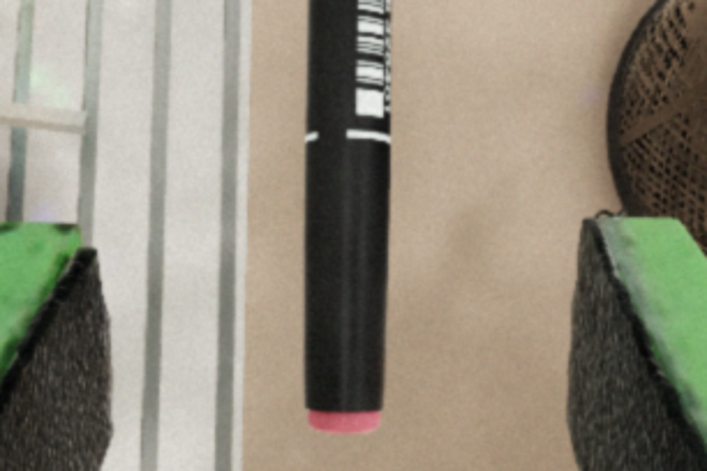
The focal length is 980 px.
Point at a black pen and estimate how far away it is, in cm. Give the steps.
Position in the image: (331, 243)
Edge pixels: (307, 74), (390, 75)
Span in the image = √((390 − 307)² + (75 − 74)²) = 83 px
Real span ≈ 1.0 cm
Distance = focal length × real span ÷ span in the image = 980 × 1.0 ÷ 83 = 11.8 cm
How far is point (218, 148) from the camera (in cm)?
34.5
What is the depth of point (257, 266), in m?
0.196
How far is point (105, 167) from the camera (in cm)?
34.4
